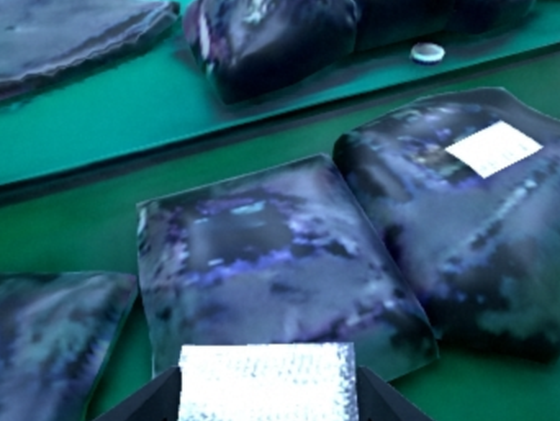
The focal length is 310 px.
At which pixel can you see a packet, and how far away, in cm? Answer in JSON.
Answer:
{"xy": [439, 231], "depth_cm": 18.7}

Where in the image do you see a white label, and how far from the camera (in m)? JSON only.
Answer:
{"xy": [251, 400], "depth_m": 0.095}

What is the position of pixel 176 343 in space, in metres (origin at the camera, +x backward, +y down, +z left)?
(-0.162, 0.073, 0.055)

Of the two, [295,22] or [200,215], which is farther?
[295,22]

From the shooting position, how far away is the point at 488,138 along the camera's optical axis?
22.6 cm

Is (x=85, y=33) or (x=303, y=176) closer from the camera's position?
(x=303, y=176)

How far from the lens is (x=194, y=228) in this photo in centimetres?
19.2

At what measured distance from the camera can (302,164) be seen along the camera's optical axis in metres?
0.23

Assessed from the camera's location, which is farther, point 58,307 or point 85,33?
point 85,33

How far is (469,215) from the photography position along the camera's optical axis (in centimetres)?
18.9

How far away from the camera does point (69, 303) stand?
6.84 inches

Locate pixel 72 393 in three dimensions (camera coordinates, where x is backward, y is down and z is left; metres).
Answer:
(-0.159, 0.099, 0.110)

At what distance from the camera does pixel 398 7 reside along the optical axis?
319 millimetres

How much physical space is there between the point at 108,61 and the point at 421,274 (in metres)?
0.40

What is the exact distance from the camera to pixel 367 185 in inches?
8.66

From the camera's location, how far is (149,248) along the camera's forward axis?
7.76 inches

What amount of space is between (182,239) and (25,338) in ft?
0.31

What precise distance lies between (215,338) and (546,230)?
0.20 metres

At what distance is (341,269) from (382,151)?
0.10 m
